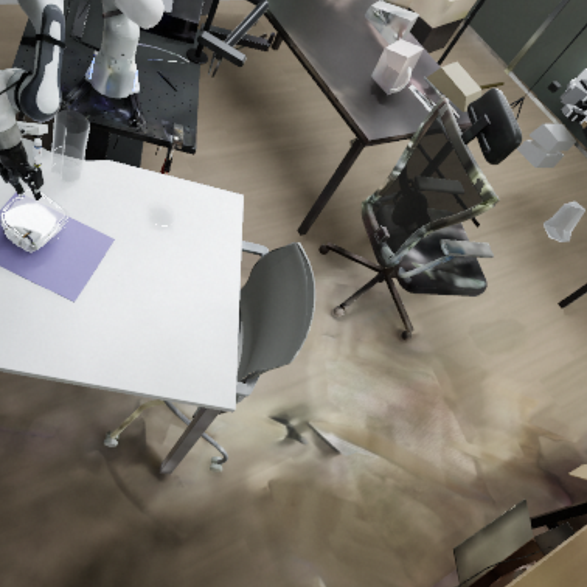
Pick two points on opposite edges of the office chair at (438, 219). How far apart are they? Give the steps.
Physical size ≈ 51.8 cm
Endpoints: (386, 177), (484, 257)
Size in the image = sqrt((484 - 386)^2 + (257 - 177)^2) = 127 px
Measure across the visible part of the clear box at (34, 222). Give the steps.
Physical size ≈ 16.6 cm
Endpoints: (11, 199), (54, 242)
Size in the image = sqrt((54 - 11)^2 + (242 - 199)^2) = 61 px
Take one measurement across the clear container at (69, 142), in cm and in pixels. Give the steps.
Physical size ≈ 21.9 cm
Endpoints: (66, 183), (73, 110)
Size in the image = sqrt((73 - 66)^2 + (183 - 110)^2) = 73 px
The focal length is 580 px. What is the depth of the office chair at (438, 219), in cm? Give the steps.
Depth = focal length * physical size / size in the image = 580 * 51.8 / 127 = 236.6 cm
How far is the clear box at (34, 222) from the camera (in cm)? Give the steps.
Depth = focal length * physical size / size in the image = 580 * 16.6 / 61 = 157.8 cm
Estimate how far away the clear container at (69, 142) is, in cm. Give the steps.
Depth = focal length * physical size / size in the image = 580 * 21.9 / 73 = 174.0 cm
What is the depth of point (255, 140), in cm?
336.4
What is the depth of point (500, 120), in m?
2.018
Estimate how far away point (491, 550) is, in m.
2.068
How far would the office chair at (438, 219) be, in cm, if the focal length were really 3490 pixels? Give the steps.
Depth = focal length * physical size / size in the image = 3490 * 51.8 / 127 = 1423.5 cm
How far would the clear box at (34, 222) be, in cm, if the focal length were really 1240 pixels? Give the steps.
Depth = focal length * physical size / size in the image = 1240 * 16.6 / 61 = 337.4 cm
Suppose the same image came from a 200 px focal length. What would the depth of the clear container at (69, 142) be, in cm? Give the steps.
Depth = focal length * physical size / size in the image = 200 * 21.9 / 73 = 60.0 cm
